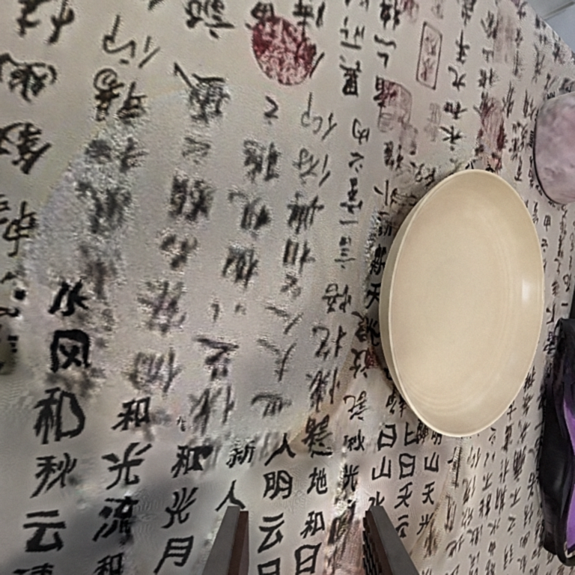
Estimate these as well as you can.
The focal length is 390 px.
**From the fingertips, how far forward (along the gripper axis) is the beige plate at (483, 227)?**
19.4 cm

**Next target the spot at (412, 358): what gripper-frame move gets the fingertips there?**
Right by 8.5 cm, up by 2.6 cm and forward by 15.0 cm

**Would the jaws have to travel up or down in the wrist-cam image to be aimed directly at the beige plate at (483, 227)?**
Up

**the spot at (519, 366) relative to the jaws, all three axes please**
Right by 19.3 cm, up by 0.7 cm and forward by 19.8 cm

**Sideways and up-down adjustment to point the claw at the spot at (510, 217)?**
Right by 17.8 cm and up by 13.4 cm

